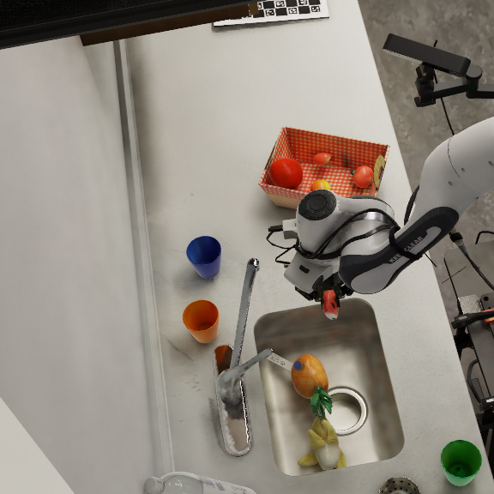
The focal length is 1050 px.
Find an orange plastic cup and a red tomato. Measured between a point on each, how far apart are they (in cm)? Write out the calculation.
Orange plastic cup: at (206, 320), depth ≈ 231.8 cm
Red tomato: at (278, 169), depth ≈ 237.4 cm
Offset across the image ≈ 37.2 cm
Depth offset = 237.4 - 231.8 = 5.6 cm
Distance = √(offset across the image² + depth offset²) = √(37.2² + 5.6²) = 37.6 cm
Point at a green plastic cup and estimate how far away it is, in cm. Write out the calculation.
Pixel: (462, 454)
Edge pixels: (445, 446), (475, 476)
Span in the image = √((475 - 445)² + (476 - 446)²) = 42 px
Real span ≈ 8.1 cm
Distance from the camera = focal length · real span / span in the image = 1050 · 8.1 / 42 = 202.5 cm
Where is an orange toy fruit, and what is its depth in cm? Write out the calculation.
Pixel: (302, 378)
Edge pixels: (295, 388), (322, 365)
Span in the image = √((322 - 295)² + (388 - 365)²) = 35 px
Real span ≈ 8.0 cm
Distance from the camera = focal length · real span / span in the image = 1050 · 8.0 / 35 = 240.0 cm
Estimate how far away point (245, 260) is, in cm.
240.7
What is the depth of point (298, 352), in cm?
243.9
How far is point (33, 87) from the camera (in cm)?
154.2
